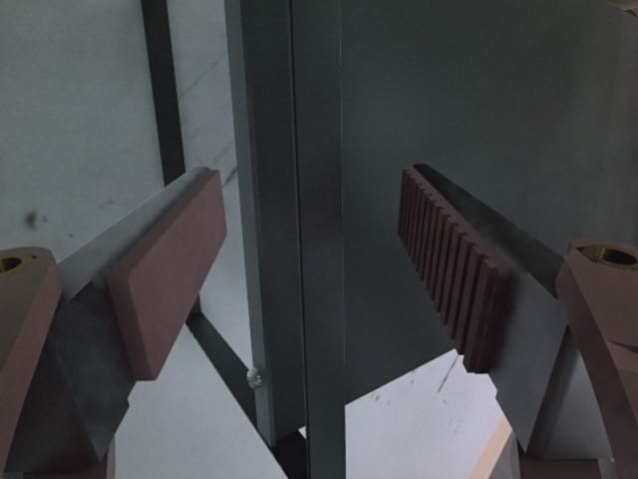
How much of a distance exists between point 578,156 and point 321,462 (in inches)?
10.75

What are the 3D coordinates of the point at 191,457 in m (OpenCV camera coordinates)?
(-0.100, 0.172, 0.301)

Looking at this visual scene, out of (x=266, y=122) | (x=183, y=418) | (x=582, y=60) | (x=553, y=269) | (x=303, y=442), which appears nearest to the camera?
(x=553, y=269)

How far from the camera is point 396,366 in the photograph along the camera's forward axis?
19.2cm

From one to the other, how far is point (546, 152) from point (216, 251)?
0.235 metres

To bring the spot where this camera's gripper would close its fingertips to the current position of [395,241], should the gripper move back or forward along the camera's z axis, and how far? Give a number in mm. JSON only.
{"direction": "forward", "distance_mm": 66}

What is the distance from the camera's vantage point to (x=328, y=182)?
0.343 feet

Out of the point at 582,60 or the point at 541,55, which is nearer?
the point at 541,55

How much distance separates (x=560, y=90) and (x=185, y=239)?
263mm

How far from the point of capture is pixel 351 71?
143mm

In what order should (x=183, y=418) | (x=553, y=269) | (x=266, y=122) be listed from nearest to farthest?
(x=553, y=269)
(x=266, y=122)
(x=183, y=418)

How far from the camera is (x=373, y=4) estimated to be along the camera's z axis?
143 millimetres

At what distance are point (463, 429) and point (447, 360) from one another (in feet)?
0.455

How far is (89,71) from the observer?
8.53 inches

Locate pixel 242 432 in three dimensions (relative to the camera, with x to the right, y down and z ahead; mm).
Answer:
(-65, 164, 325)

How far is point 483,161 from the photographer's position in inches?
8.08

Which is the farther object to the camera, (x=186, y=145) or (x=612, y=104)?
(x=612, y=104)

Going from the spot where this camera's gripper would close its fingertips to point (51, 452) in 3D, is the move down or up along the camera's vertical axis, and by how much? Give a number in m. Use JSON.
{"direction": "down", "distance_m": 0.037}

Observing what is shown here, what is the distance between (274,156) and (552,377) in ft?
0.347

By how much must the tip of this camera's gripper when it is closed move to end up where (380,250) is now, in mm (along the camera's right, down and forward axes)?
(29, 16, 62)

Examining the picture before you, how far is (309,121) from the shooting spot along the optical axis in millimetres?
98

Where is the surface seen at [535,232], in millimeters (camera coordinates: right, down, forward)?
(145, -5, 255)

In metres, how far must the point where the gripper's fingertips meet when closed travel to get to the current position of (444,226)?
0.046

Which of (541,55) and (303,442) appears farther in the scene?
(541,55)

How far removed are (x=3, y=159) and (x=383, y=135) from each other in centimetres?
19.9

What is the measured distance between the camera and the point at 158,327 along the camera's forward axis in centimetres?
6.0

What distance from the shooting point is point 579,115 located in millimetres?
264
